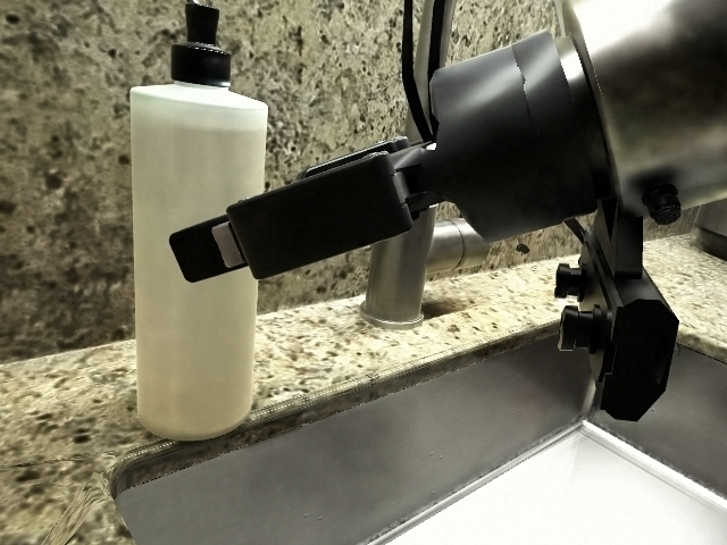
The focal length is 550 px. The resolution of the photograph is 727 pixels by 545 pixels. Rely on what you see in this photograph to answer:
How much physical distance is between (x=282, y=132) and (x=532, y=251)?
15.61 inches

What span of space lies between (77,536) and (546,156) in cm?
23.9

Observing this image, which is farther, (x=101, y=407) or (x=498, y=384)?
(x=498, y=384)

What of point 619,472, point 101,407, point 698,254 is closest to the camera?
point 101,407

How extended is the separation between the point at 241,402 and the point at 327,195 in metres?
0.17

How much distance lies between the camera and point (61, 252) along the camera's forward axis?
343mm

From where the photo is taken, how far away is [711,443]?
0.53 meters

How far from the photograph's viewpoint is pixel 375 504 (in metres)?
0.42

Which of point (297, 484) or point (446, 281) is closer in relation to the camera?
point (297, 484)

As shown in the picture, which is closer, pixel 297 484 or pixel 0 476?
pixel 0 476

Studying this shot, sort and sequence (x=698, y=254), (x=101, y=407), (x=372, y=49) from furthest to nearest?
1. (x=698, y=254)
2. (x=372, y=49)
3. (x=101, y=407)

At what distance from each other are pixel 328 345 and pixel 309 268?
3.21 inches

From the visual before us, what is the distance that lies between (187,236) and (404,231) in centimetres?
9.6

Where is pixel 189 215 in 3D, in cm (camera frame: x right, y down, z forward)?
(-7.9, -2.6, 25.2)

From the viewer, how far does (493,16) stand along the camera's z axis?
50.6cm

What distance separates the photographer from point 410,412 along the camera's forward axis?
418 millimetres

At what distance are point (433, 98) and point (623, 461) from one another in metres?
0.53

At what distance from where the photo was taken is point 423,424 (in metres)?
0.43

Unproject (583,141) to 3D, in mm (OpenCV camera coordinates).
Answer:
(74, -44, 181)

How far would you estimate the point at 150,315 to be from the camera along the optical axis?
0.27 metres

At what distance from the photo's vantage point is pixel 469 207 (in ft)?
0.66

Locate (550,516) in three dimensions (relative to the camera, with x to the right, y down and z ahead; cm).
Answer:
(17.3, 22.5, 49.7)

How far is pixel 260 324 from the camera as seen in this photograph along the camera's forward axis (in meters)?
0.44
